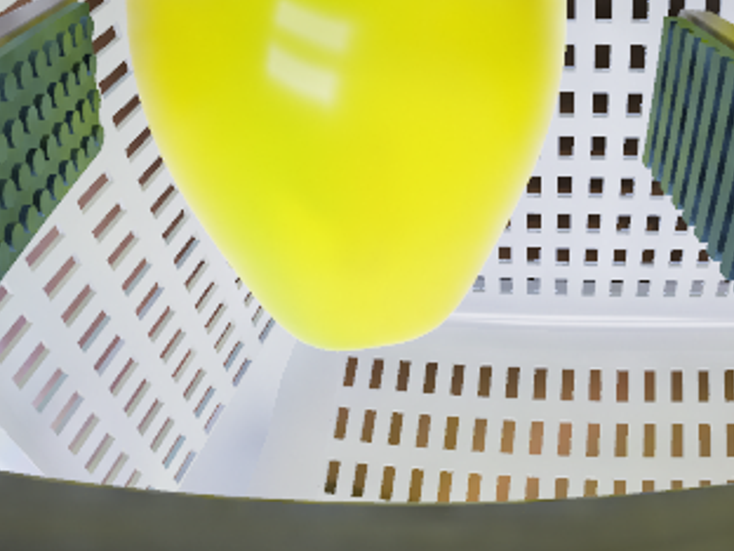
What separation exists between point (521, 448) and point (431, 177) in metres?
0.118

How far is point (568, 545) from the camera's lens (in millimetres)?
23

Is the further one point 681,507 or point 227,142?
point 227,142

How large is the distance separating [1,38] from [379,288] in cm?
6.8

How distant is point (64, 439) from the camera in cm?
13.9

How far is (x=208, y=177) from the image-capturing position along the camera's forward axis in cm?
10.1

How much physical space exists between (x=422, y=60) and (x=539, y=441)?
21.7 centimetres

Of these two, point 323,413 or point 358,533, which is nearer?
point 358,533

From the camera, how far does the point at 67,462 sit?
14.0 centimetres

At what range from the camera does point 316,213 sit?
0.100m

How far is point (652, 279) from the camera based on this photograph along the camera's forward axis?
7.41 inches

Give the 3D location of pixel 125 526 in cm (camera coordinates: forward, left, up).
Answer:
(2.3, 0.8, -0.8)

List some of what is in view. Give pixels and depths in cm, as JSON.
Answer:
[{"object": "yellow papaya", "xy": [422, 45], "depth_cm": 8.4}]

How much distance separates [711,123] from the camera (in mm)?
82

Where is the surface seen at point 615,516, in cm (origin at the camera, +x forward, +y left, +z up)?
(2.4, -0.8, -0.8)

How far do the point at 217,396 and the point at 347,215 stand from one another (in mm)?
103

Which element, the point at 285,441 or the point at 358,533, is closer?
the point at 358,533

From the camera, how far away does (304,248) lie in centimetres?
10.7
